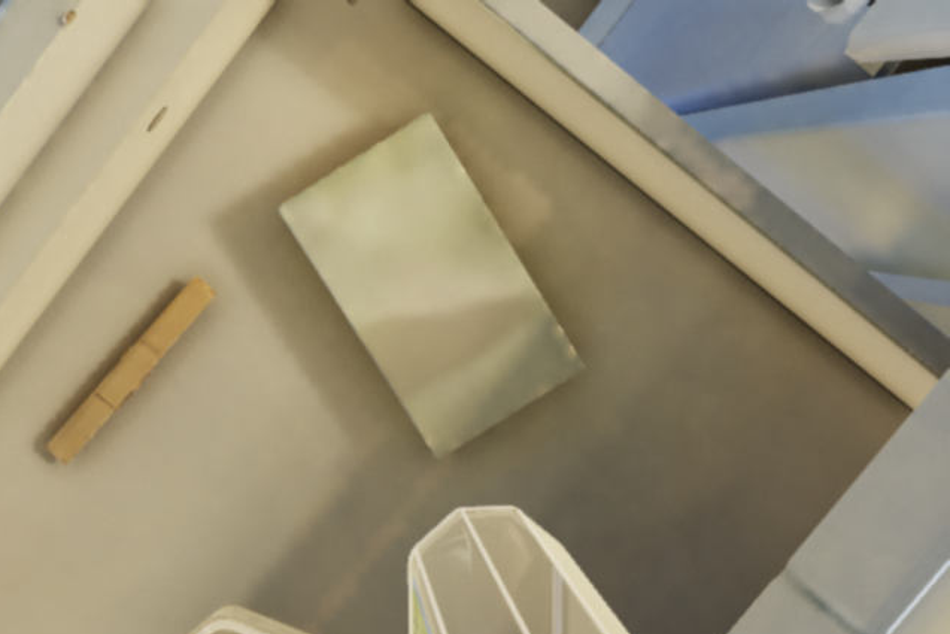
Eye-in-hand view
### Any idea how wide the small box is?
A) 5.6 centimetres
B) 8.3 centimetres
A

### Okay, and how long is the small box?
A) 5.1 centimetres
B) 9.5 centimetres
B

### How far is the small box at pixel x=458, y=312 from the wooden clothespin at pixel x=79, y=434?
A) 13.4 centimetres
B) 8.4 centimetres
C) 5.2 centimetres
A

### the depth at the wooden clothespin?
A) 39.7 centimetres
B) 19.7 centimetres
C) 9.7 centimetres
A

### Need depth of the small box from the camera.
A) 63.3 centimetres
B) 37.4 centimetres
B

